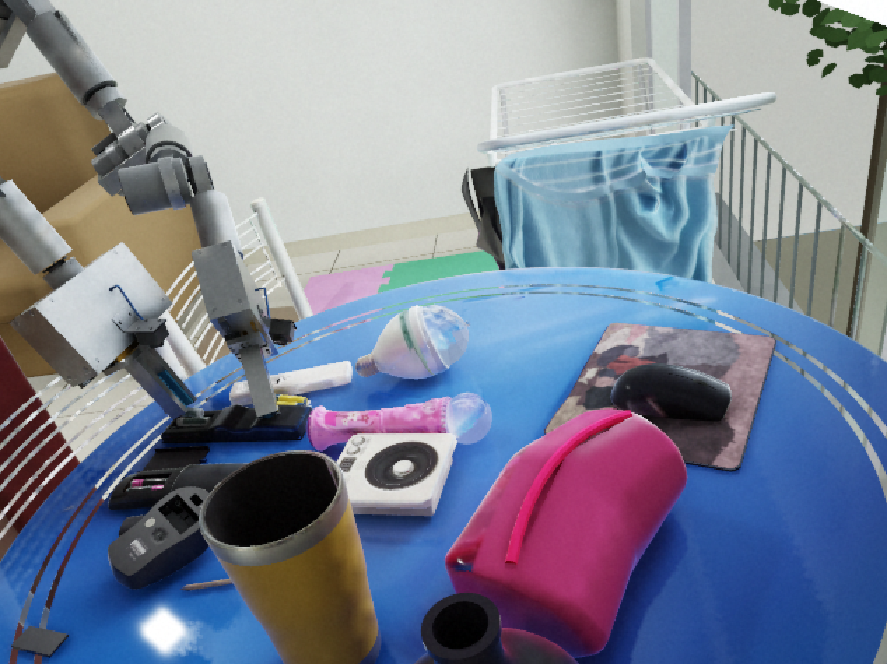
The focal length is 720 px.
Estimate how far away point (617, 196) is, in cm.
130.7
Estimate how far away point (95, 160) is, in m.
1.036
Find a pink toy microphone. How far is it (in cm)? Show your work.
Location: (460, 413)
Edges: (306, 424), (492, 417)
Apparent size = √((492 − 306)² + (424 − 417)²) = 186 px
Physical size ≈ 19.0 cm
Distance = focal length × physical size / apparent size = 720 × 19.0 / 186 = 73.5 cm
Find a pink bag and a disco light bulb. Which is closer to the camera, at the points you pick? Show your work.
Pink bag: at (570, 503), depth ≈ 49.7 cm
Disco light bulb: at (421, 350), depth ≈ 78.8 cm
Depths: 49.7 < 78.8
Answer: pink bag
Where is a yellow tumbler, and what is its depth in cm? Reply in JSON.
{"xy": [302, 590], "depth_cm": 44.4}
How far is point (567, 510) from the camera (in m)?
0.493
